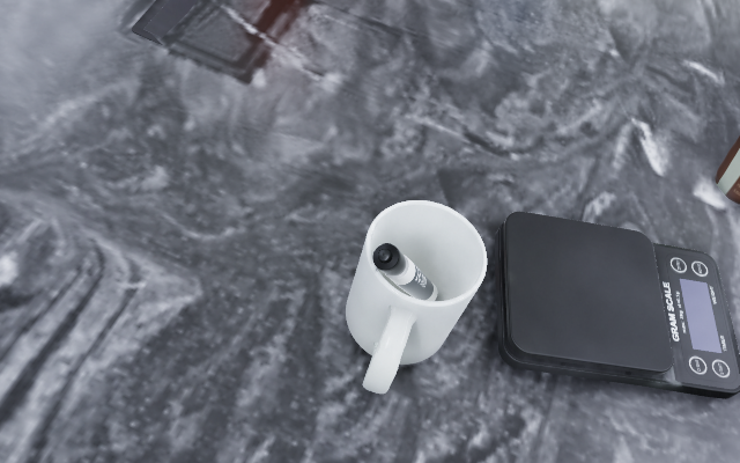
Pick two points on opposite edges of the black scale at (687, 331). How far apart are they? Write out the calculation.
True size ≈ 19.8 cm
Edge pixels: (496, 286), (731, 321)
Size in pixels = √((731 - 496)² + (321 - 286)²) = 238 px
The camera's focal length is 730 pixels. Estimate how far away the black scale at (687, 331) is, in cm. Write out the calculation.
Distance from the camera = focal length × true size / size in pixels = 730 × 19.8 / 238 = 60.7 cm
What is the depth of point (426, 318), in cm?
47.1
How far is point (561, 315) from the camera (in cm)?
55.0
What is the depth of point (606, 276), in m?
0.58
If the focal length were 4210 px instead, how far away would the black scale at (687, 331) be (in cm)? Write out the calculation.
Distance from the camera = focal length × true size / size in pixels = 4210 × 19.8 / 238 = 350.2 cm
